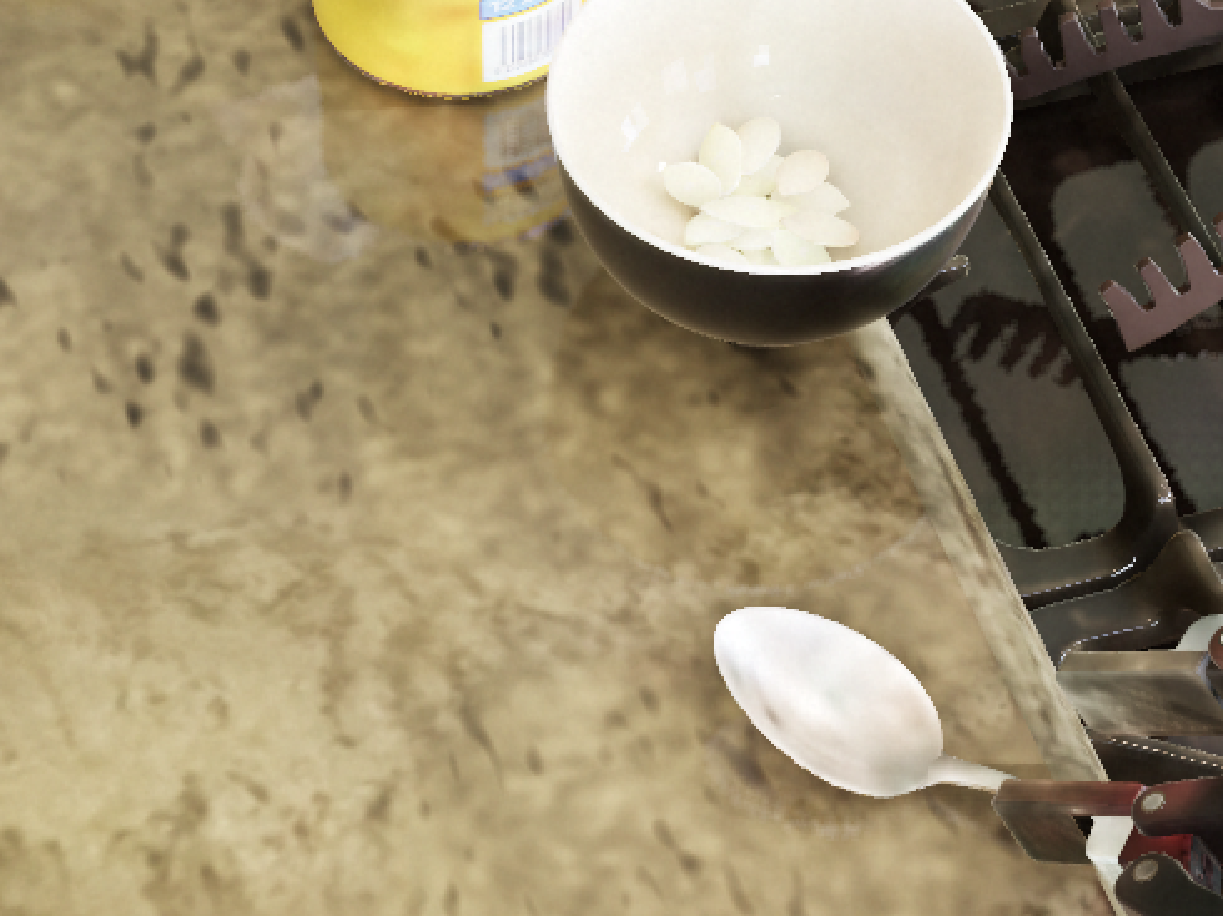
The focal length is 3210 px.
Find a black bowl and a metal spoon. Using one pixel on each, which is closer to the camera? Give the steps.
Black bowl: at (687, 58), depth ≈ 83.7 cm
Metal spoon: at (779, 675), depth ≈ 74.3 cm
Depths: 74.3 < 83.7
Closer: metal spoon
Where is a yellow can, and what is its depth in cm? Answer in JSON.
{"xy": [450, 33], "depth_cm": 85.6}
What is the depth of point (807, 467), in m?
0.80
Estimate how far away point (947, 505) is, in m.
0.79
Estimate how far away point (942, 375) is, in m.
1.02
